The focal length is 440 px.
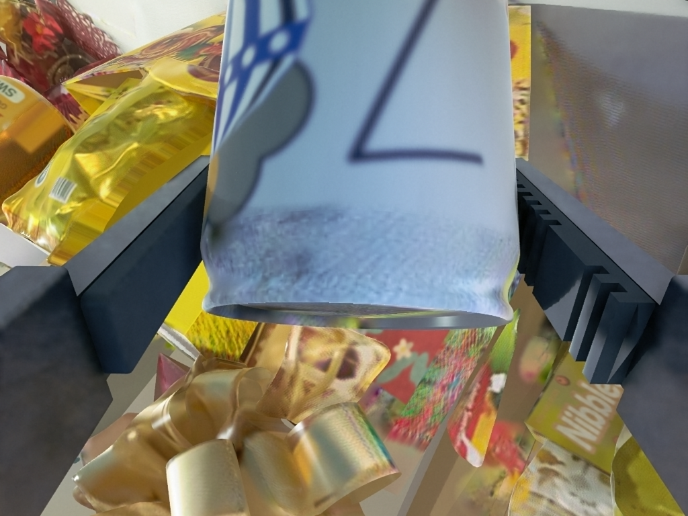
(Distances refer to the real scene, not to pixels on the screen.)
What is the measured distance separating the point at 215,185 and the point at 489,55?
0.158 ft

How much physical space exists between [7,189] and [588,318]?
35.6 centimetres

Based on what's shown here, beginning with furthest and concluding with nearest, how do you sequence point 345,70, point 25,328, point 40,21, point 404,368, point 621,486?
point 40,21, point 621,486, point 404,368, point 345,70, point 25,328

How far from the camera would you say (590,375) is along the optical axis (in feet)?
0.175

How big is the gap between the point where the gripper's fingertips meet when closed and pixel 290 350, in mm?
121

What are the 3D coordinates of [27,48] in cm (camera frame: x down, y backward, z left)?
(-28.7, -60.1, 43.2)

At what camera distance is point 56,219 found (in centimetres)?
22.8

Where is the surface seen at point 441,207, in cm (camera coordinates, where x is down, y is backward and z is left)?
(-0.7, -5.9, -1.3)

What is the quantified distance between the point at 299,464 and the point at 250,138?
14.4cm

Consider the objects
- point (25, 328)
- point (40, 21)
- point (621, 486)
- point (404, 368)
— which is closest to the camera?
point (25, 328)

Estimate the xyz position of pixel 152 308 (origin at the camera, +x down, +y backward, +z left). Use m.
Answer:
(0.007, -0.060, 0.026)

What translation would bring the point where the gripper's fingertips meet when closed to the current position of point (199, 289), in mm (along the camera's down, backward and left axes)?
(32, -123, 76)

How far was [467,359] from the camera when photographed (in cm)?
24.1

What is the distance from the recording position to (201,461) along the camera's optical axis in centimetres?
15.8

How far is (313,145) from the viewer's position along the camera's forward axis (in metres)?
0.059

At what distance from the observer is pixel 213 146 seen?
76 mm

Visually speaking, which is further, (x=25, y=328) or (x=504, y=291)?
(x=504, y=291)

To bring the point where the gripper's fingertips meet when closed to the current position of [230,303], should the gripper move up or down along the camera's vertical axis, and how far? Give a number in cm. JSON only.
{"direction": "down", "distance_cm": 2.3}

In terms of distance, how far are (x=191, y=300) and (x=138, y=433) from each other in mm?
63

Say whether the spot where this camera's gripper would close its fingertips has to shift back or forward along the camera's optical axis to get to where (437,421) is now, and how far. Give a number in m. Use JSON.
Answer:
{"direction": "forward", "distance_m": 0.138}

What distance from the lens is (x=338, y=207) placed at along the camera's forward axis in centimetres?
5.7

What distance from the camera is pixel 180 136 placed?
0.835 ft

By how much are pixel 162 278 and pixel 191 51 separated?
12.74 inches

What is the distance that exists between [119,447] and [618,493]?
0.824 feet

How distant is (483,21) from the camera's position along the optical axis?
70mm

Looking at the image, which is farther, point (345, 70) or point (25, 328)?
point (345, 70)

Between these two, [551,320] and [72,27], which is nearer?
[551,320]
